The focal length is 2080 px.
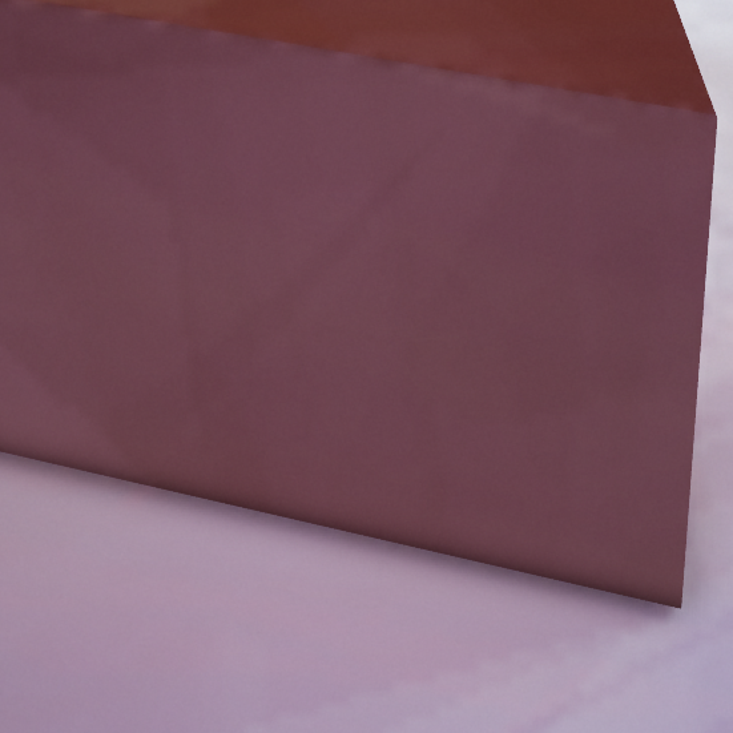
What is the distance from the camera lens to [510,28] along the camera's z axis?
1.191 feet

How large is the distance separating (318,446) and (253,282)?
1.91 inches

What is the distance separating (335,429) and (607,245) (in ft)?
0.296

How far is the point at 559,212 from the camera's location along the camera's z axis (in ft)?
1.222

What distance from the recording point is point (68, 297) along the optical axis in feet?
1.439

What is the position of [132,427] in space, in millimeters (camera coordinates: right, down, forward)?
(-52, 14, 466)

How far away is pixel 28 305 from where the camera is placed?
44.5 centimetres

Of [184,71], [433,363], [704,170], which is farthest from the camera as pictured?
[433,363]

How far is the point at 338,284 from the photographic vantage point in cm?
40.7

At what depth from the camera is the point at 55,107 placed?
397mm

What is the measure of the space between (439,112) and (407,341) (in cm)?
6.2

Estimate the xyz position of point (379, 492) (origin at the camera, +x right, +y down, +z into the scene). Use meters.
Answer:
(0.003, 0.028, 0.453)

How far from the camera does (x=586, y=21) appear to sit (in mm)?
363

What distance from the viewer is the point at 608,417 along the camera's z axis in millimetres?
409

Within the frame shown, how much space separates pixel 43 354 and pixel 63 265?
3.2 centimetres

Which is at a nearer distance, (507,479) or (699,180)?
(699,180)

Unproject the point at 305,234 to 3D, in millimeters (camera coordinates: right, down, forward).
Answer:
(-12, -25, 400)

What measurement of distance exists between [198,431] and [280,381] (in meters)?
0.032

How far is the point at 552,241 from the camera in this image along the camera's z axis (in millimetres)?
379

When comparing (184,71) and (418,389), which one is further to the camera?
(418,389)

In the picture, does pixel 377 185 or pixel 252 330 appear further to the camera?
pixel 252 330

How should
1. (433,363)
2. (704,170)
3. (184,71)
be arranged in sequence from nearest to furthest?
(704,170) → (184,71) → (433,363)

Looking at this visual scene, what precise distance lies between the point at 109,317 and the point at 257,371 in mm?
34
